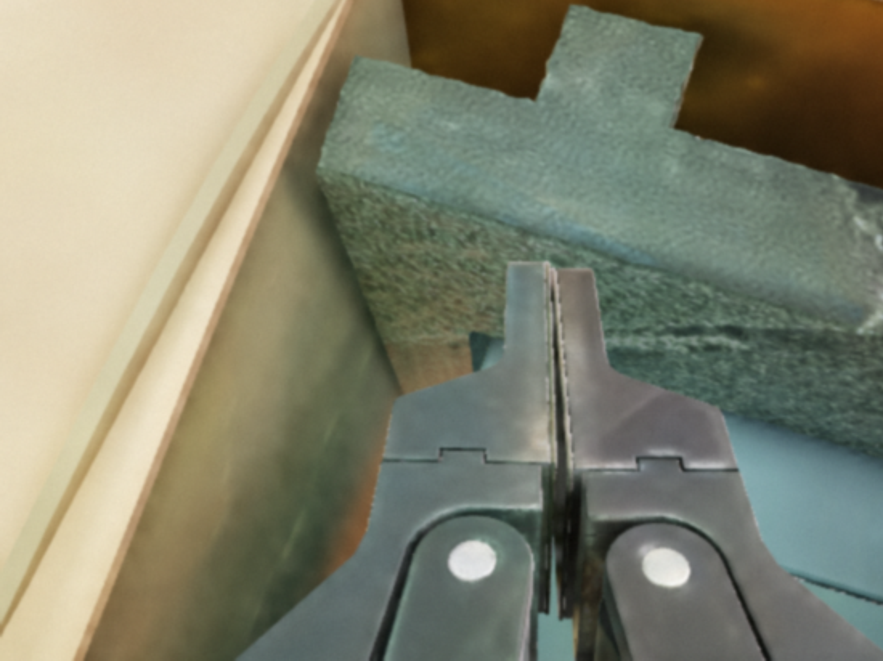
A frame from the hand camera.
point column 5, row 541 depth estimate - 7.6 inches
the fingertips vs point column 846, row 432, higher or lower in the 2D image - higher
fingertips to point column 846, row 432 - 8.3 inches
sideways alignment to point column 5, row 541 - 4.5 inches left
